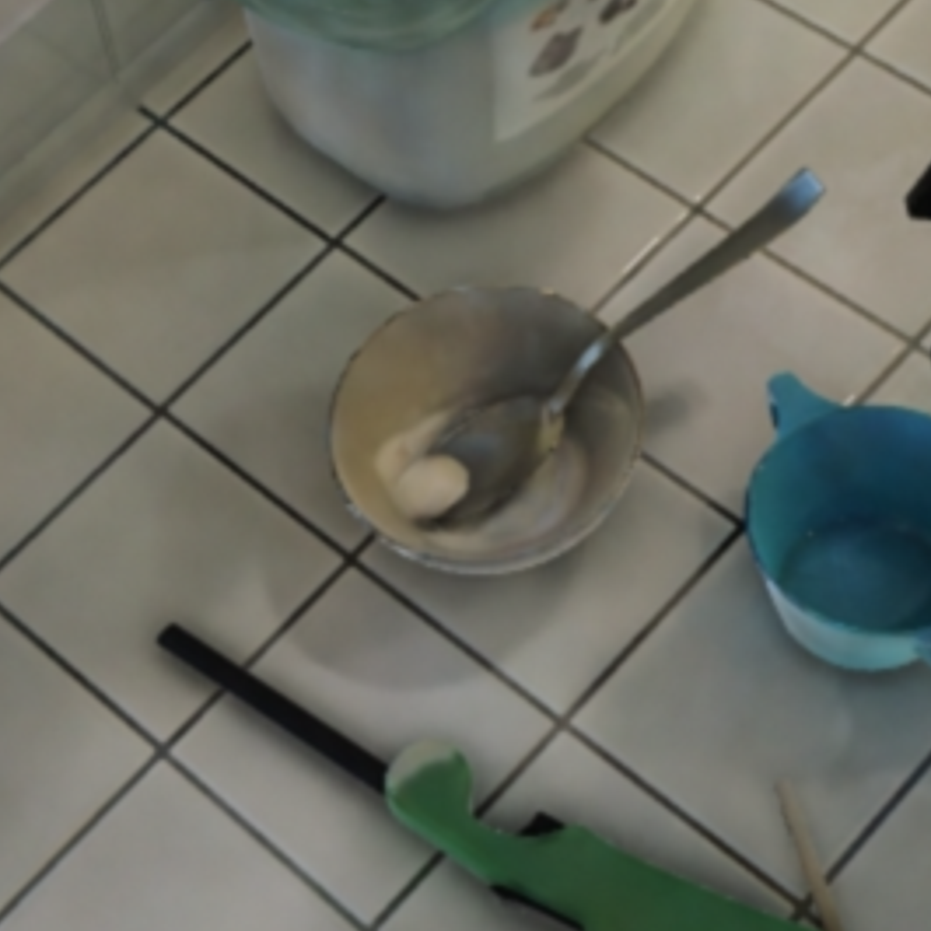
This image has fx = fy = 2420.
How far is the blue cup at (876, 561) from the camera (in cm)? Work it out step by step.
Physical size ≈ 10.0 cm
Edges: (851, 668), (912, 410)
Size in the image = √((912 - 851)² + (668 - 410)²) = 265 px
Distance from the camera = focal length × physical size / size in the image = 2420 × 10.0 / 265 = 91.3 cm
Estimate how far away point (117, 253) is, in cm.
110.0
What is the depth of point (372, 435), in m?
0.99
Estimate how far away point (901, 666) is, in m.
0.93
